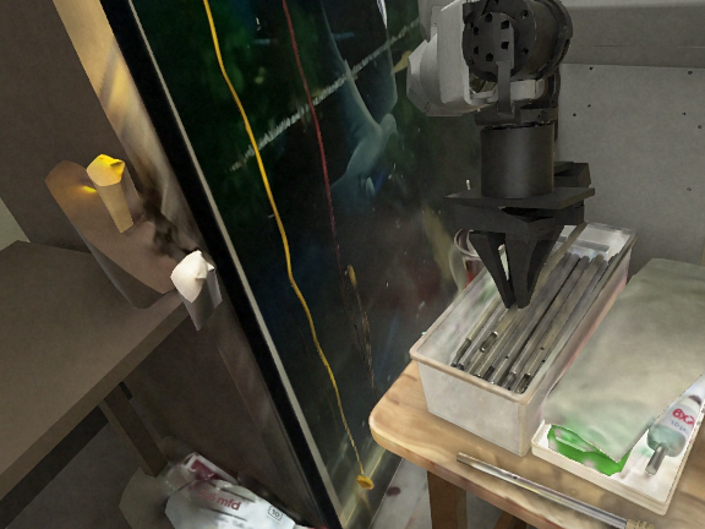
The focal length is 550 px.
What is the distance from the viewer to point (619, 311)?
0.539 metres

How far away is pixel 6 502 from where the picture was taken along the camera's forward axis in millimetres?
1322

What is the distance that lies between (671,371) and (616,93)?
0.332 m

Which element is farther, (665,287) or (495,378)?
(665,287)

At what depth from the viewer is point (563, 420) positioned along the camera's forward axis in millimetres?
452

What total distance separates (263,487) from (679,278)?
0.715 meters

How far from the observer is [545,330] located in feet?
1.783

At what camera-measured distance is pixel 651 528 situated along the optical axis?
40.0 cm

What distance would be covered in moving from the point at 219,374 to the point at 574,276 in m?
0.471

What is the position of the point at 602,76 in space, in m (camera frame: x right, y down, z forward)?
(0.287, -0.216, 0.637)

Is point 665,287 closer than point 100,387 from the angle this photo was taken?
No

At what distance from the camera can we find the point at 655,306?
535 mm

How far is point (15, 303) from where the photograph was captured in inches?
24.82

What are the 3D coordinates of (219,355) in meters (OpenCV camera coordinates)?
(-0.174, 0.120, 0.711)

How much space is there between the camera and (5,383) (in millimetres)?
510

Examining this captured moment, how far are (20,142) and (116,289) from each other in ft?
0.797

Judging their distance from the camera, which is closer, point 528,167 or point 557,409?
point 528,167
